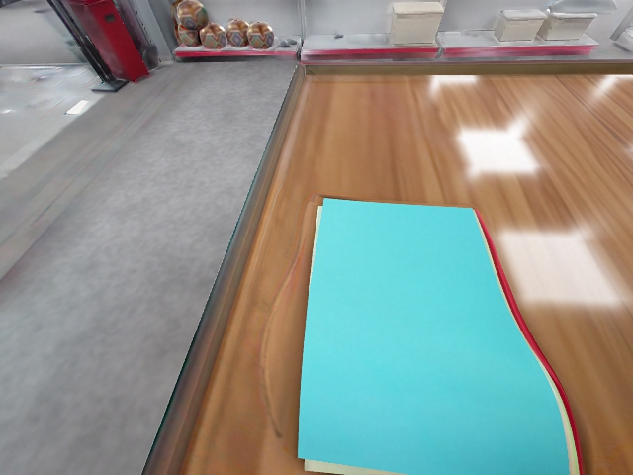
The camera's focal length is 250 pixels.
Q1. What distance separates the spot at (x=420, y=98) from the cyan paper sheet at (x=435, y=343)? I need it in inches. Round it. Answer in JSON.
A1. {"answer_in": 21}

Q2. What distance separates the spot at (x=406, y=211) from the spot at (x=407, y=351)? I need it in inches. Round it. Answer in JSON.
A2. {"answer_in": 8}

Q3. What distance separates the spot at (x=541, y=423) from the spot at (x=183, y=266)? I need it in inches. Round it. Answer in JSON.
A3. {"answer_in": 47}

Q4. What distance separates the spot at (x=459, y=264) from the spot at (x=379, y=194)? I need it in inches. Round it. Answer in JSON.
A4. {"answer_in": 6}

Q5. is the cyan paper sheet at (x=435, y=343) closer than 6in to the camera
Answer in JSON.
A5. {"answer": false}

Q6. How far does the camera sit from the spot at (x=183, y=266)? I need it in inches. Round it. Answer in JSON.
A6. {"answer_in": 44}

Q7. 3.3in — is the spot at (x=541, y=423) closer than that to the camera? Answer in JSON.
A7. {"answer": false}

